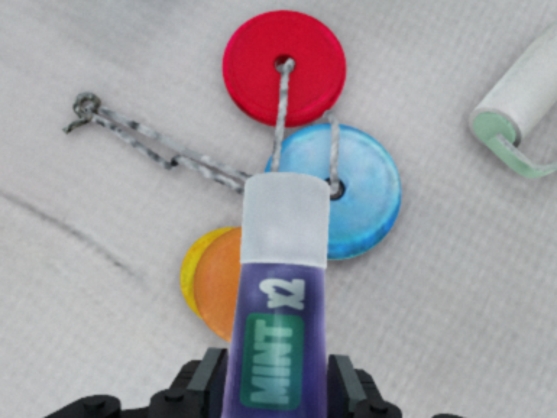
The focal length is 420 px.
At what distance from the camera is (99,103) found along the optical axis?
34.5 centimetres

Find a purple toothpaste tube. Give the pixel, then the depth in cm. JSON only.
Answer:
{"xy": [265, 355], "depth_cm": 13.3}

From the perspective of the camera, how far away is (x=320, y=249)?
14.4cm

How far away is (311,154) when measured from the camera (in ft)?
1.092

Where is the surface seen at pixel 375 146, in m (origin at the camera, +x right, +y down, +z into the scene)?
(0.076, -0.044, 0.335)

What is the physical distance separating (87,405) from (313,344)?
7.0 centimetres

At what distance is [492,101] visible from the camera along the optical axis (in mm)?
320

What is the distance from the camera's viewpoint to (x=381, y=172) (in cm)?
33.0

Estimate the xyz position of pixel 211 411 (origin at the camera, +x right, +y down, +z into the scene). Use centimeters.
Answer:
(-1.9, 6.0, 11.6)

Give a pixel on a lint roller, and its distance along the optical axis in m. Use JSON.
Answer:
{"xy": [536, 68], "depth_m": 0.323}

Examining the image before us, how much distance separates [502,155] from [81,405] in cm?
33.0

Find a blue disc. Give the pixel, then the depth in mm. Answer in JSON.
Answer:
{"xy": [376, 204], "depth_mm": 323}

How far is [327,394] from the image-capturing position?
14.2cm

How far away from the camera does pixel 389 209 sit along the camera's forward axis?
322 mm

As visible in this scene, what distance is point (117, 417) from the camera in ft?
0.318

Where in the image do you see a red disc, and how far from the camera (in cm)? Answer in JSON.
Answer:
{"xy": [316, 96], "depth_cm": 34.4}

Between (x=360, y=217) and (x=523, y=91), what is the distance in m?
0.146
